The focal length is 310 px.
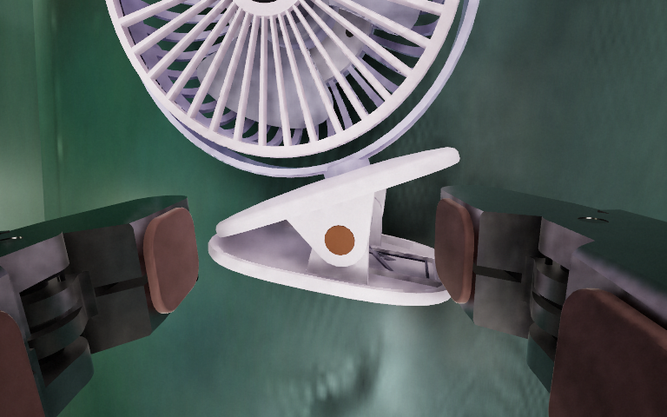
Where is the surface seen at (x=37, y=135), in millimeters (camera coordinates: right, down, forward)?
(-227, -56, 238)

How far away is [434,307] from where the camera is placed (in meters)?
0.176

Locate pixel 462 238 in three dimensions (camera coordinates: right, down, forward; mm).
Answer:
(36, 8, 87)

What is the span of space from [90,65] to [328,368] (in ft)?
0.836

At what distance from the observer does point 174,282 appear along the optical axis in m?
0.097

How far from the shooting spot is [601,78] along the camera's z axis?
0.149 meters

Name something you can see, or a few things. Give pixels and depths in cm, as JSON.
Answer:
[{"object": "white fan", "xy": [344, 242], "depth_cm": 11.2}]

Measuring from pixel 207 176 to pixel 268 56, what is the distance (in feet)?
0.291

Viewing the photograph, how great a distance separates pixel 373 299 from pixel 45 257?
87 millimetres

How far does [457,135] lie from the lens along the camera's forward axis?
165 mm

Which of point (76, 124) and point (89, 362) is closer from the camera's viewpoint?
point (89, 362)

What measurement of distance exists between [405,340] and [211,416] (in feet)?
0.485

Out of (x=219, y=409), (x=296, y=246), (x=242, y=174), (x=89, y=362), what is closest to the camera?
(x=89, y=362)

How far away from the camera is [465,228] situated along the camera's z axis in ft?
0.280

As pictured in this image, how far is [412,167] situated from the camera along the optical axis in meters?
0.105

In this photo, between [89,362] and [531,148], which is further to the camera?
[531,148]

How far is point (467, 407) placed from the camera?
17.8 cm

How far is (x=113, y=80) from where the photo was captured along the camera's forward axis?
0.206 metres
